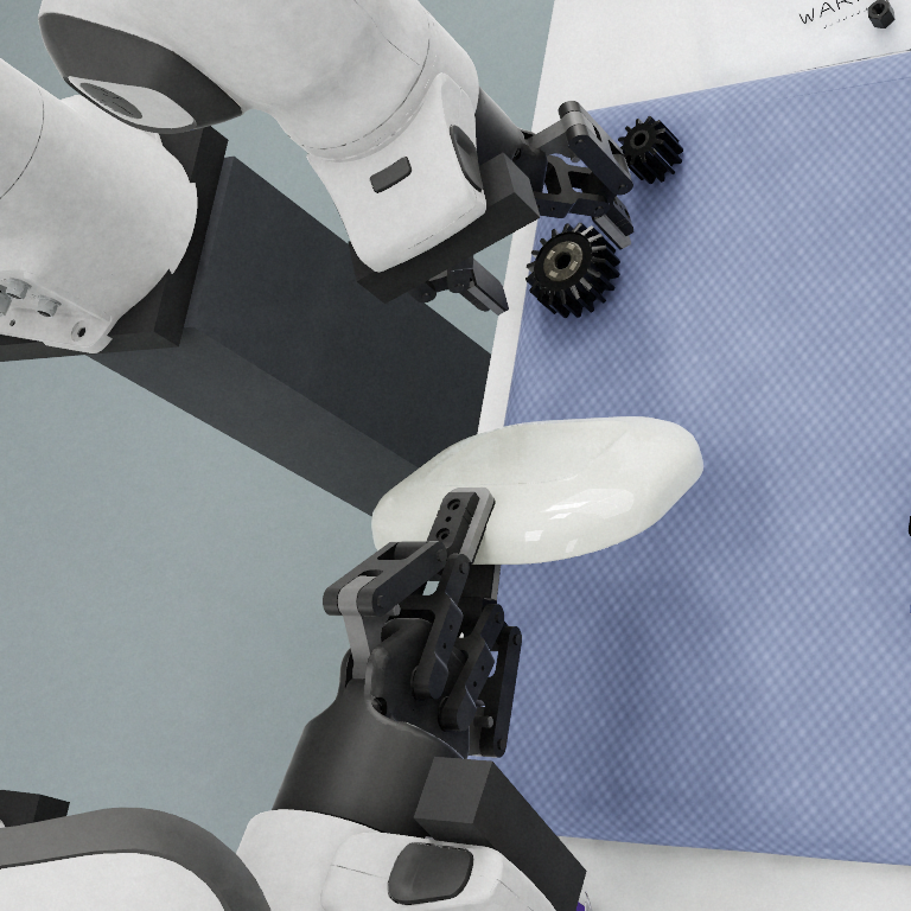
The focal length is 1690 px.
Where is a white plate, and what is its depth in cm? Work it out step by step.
Location: (606, 504)
Edge pixels: (376, 506), (699, 477)
Size in the image = sqrt((699 - 376)**2 + (506 - 477)**2) = 324 px
True size ~ 15.1 cm
Depth = focal length * true size / size in the image = 1690 * 15.1 / 324 = 78.8 cm
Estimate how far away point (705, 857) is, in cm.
84.3
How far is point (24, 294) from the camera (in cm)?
120.6
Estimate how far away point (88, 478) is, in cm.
225.3
